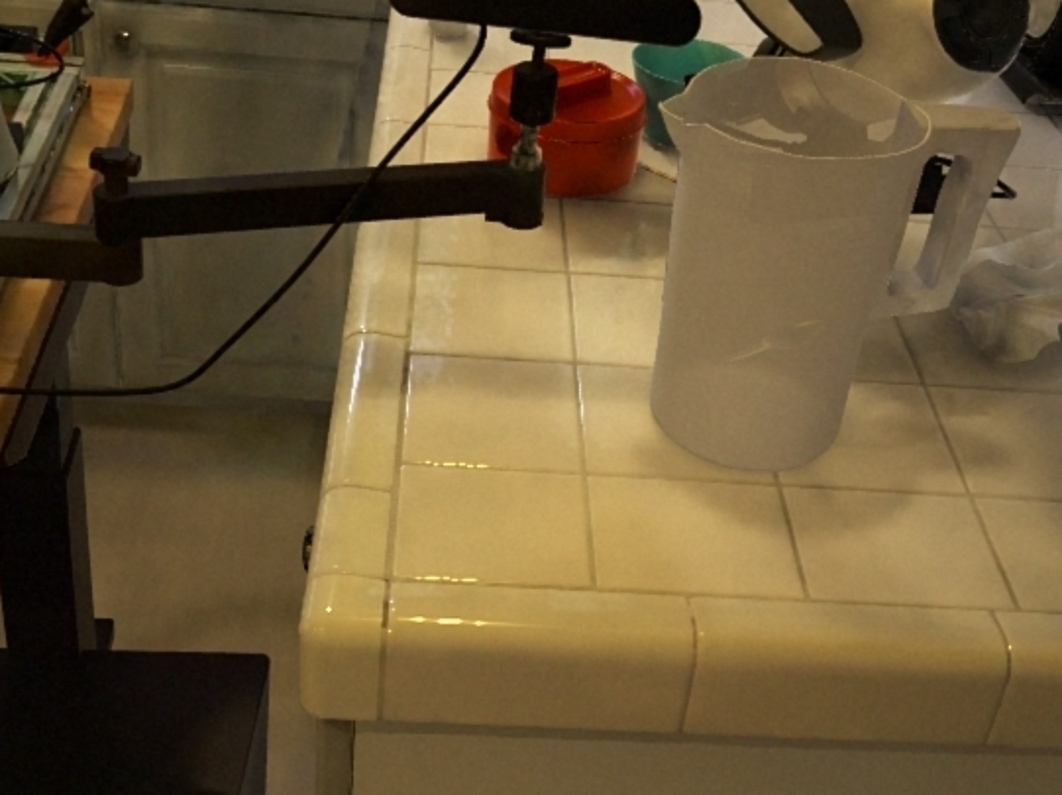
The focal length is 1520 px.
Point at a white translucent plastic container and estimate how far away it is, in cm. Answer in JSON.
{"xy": [731, 375], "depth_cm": 84.1}
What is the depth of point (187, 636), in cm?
201.4
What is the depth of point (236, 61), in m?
2.027
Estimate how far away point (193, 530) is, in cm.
219.1
